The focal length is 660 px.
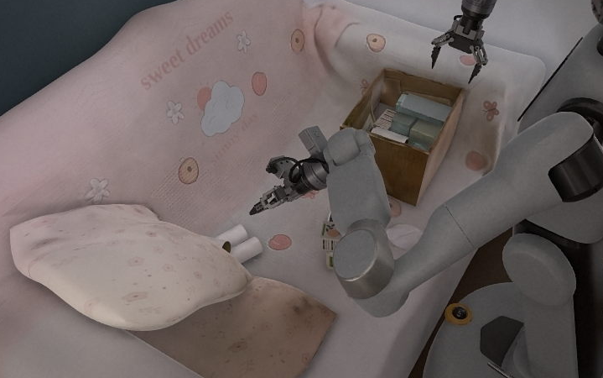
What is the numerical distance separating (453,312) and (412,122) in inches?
21.24

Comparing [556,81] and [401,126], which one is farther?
[401,126]

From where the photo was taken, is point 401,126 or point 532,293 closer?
point 532,293

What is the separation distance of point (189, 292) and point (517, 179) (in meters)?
0.667

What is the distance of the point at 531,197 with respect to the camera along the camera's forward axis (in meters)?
0.966

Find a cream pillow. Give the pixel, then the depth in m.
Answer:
(88, 263), 1.250 m

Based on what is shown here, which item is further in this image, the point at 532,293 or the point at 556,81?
the point at 532,293

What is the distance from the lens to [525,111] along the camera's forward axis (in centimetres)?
118.6

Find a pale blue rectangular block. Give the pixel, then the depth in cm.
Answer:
[412,100], 188.8 cm

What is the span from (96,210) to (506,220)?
865 millimetres

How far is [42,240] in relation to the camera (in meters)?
1.284

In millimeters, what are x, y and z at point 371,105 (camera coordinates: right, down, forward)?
(200, -239, 1886)

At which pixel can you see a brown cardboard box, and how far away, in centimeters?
(416, 173), 170.6 centimeters

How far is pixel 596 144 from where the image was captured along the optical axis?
960 mm

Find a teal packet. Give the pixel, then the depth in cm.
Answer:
(403, 123), 187.1 cm

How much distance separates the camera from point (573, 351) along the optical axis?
139.7 centimetres

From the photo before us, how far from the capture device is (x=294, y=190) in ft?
4.609

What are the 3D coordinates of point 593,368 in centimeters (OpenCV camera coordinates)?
(65.1, 39.9, 146.7)

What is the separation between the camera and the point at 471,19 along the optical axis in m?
1.541

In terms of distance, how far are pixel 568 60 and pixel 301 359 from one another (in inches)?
31.47

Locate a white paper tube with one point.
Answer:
(242,254)

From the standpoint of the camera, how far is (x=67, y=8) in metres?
1.501
